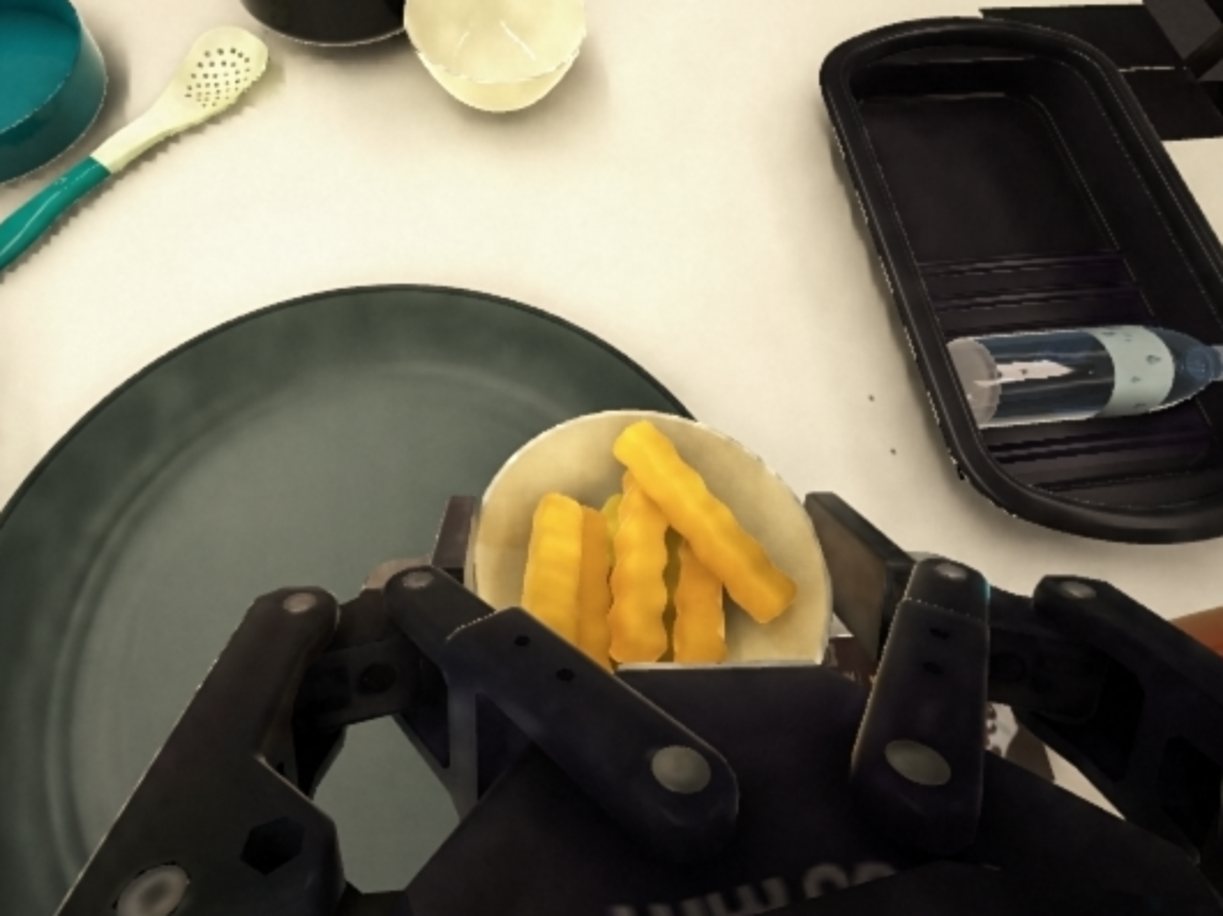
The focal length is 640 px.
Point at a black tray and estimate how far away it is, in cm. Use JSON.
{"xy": [1016, 208], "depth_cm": 31.1}
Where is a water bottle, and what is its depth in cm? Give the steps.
Position in the image: (1074, 365)
Edge pixels: (1090, 327), (1098, 417)
Span in the image = √((1098 − 1090)² + (417 − 327)²) = 90 px
True span ≈ 3.5 cm
Distance from the camera = focal length × true span ÷ span in the image = 640 × 3.5 ÷ 90 = 24.9 cm
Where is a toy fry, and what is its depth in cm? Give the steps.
Position in the image: (716, 522)
Edge pixels: (623, 431), (781, 611)
Span in the image = √((781 − 623)² + (611 − 431)²) = 240 px
True span ≈ 5.5 cm
Distance from the camera = focal length × true span ÷ span in the image = 640 × 5.5 ÷ 240 = 14.7 cm
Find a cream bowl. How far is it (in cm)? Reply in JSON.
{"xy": [508, 63], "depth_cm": 32.4}
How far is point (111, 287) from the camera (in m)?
0.269
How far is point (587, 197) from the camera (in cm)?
30.2
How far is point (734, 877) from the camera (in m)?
0.062
